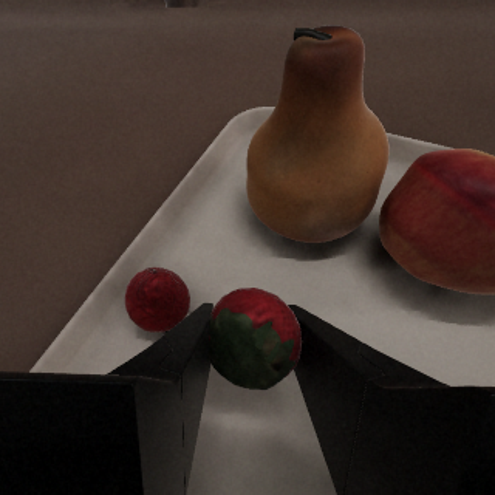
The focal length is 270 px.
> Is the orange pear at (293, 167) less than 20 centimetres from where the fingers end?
Yes
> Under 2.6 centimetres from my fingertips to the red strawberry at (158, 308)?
No
